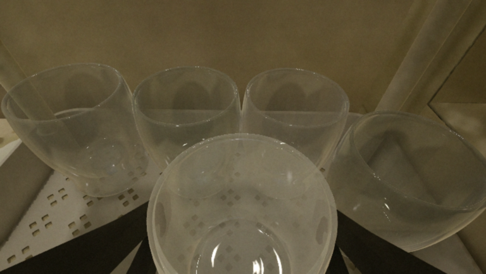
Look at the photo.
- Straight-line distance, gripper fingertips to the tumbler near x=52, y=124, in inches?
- approximately 4.4 in
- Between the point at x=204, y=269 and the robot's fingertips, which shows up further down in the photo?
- the point at x=204, y=269
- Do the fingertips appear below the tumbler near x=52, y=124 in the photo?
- yes
